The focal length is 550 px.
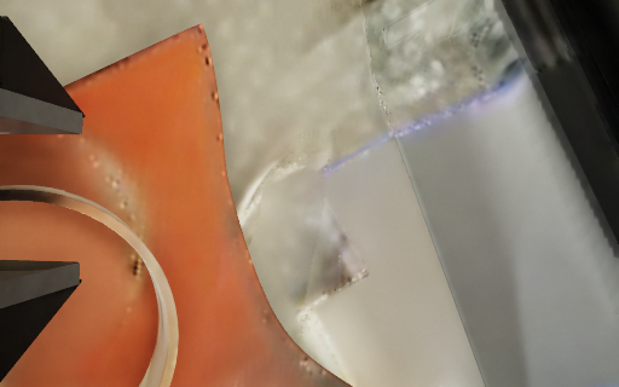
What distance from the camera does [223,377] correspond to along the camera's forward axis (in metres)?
0.218

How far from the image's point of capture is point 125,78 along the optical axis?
0.202 metres

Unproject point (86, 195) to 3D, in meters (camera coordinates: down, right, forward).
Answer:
(0.001, -0.080, 0.198)

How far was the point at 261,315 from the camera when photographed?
0.224 meters

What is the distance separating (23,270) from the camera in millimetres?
139

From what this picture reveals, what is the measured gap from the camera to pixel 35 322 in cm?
13.5

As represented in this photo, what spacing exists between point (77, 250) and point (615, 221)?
8.51 inches

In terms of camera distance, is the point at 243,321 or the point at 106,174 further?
the point at 243,321

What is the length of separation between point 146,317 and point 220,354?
3.3 centimetres

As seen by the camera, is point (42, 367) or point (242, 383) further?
point (242, 383)

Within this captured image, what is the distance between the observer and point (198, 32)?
212 millimetres

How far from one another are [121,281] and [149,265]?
2.7 centimetres

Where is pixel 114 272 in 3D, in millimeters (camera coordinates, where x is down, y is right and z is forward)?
(29, -72, 201)

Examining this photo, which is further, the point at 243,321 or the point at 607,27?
the point at 243,321

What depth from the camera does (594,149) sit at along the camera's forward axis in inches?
8.64

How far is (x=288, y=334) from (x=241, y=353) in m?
0.021

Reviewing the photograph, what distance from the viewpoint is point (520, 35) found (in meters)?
0.217
